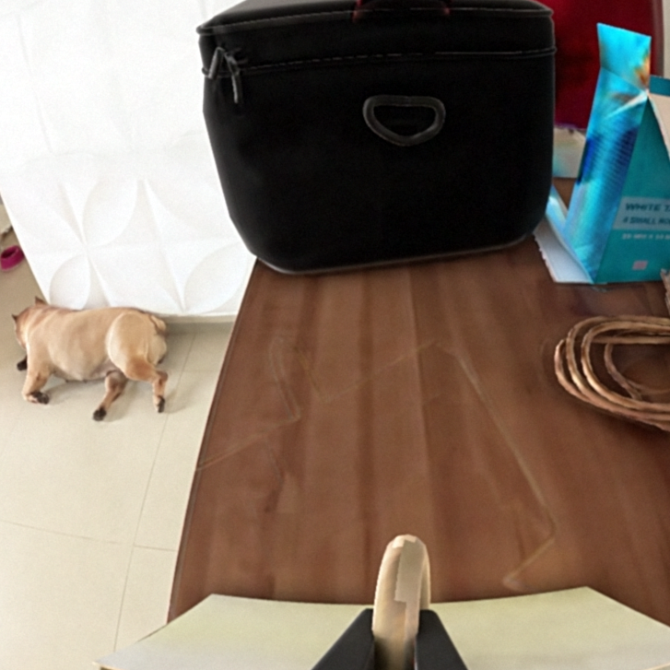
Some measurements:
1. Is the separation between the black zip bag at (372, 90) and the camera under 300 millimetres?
yes
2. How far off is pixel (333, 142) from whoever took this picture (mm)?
230
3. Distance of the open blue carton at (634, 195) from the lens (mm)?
212
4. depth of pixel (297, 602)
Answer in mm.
153
